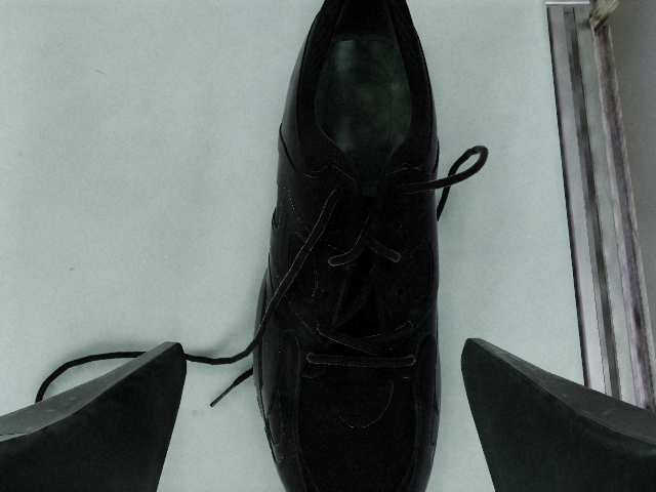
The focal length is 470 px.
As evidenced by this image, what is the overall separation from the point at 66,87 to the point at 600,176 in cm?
38.0

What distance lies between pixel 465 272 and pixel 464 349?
16.2cm

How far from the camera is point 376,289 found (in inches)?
8.23

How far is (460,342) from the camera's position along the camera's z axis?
0.967ft

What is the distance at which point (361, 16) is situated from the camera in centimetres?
24.5

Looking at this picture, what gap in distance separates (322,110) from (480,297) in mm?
152

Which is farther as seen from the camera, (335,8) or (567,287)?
(567,287)

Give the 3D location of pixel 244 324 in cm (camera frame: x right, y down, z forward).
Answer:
(-5.3, 4.9, 29.9)

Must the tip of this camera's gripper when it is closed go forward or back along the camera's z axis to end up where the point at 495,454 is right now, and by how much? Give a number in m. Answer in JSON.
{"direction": "back", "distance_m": 0.018}

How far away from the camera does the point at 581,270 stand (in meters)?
0.32

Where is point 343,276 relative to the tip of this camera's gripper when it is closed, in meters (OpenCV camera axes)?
(0.008, -0.014, 0.065)

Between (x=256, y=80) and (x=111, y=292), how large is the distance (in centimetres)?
17.4

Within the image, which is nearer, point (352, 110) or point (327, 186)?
point (327, 186)

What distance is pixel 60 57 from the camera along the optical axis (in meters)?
0.34

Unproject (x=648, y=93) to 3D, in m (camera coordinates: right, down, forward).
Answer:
(0.230, -0.109, 0.340)

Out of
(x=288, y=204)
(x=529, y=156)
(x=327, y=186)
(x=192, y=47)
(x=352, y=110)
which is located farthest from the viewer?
(x=192, y=47)

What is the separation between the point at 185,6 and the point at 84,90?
0.10 metres

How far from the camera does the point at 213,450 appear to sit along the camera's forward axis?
0.932 feet

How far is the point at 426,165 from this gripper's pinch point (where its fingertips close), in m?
0.11

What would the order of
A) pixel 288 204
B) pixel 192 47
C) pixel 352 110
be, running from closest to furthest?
pixel 288 204
pixel 352 110
pixel 192 47

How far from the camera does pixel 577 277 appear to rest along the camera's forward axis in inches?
12.49

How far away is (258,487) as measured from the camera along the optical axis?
279 millimetres

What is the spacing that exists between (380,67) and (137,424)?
24.0 centimetres

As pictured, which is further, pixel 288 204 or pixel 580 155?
pixel 580 155

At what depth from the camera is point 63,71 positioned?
0.34 meters

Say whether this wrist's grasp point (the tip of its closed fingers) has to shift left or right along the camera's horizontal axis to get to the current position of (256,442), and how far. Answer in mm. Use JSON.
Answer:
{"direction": "left", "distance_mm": 41}

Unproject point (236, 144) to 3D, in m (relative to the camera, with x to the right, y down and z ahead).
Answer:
(-0.063, -0.070, 0.324)
